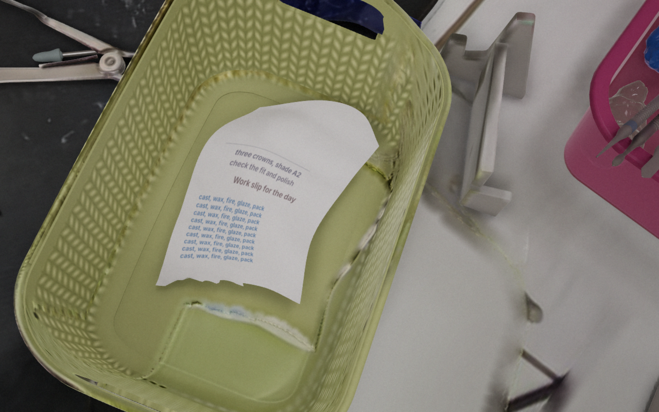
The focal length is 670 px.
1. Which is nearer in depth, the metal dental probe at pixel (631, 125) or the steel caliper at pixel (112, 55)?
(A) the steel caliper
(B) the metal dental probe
B
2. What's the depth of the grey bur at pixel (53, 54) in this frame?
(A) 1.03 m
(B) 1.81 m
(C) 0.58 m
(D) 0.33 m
D
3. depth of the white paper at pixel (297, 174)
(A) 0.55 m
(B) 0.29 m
B
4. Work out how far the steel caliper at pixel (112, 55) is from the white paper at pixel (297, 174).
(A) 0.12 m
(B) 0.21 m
A
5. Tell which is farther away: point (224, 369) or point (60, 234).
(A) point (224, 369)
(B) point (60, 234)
A
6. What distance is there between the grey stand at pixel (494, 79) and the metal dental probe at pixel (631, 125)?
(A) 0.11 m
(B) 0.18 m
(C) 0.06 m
C
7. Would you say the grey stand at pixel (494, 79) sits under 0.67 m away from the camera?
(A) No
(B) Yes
B
